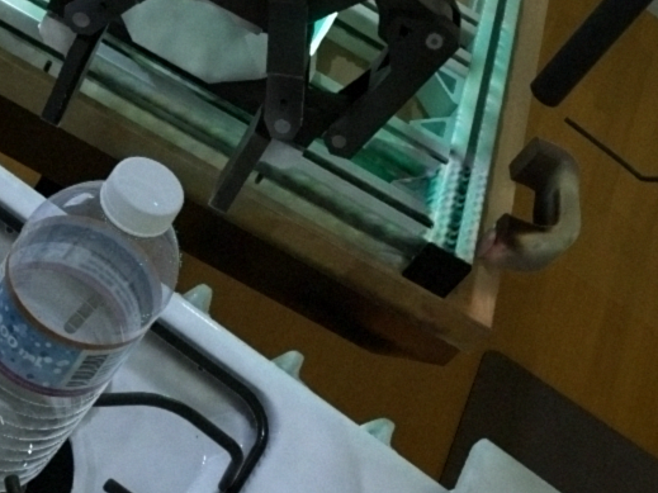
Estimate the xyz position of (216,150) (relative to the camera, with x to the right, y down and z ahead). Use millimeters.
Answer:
(-79, -68, 813)

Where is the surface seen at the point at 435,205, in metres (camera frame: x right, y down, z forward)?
(0.079, -0.030, 0.857)

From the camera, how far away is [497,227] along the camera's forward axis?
891 mm

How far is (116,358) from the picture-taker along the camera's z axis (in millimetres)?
455

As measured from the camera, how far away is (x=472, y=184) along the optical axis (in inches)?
35.09

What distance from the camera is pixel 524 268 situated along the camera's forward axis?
91.2 centimetres

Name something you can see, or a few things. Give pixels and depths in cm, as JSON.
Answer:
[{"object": "plastic water bottle", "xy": [24, 351], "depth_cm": 44.5}]

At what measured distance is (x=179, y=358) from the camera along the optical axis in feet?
2.06

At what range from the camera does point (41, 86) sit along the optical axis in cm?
80.0

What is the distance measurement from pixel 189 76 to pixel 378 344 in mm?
261

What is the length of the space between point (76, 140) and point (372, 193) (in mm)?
218

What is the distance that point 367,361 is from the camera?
1.99 m

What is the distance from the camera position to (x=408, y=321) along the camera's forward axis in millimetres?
887
